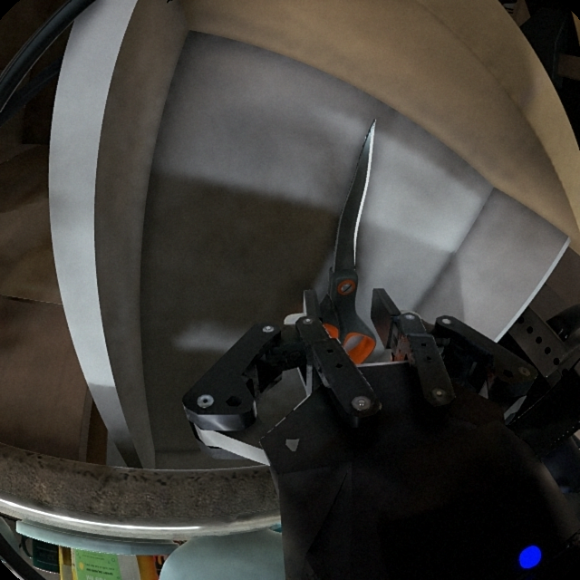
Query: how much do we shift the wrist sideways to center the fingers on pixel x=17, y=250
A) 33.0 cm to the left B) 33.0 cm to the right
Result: A
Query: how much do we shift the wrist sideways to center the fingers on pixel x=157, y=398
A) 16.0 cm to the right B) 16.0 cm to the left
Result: B
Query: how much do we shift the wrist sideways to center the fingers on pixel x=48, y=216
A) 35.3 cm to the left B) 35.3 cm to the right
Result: A
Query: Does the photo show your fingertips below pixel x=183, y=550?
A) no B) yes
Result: A
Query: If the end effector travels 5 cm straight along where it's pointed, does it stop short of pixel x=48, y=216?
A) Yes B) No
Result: A
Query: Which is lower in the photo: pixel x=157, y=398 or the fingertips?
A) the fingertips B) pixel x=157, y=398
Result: B
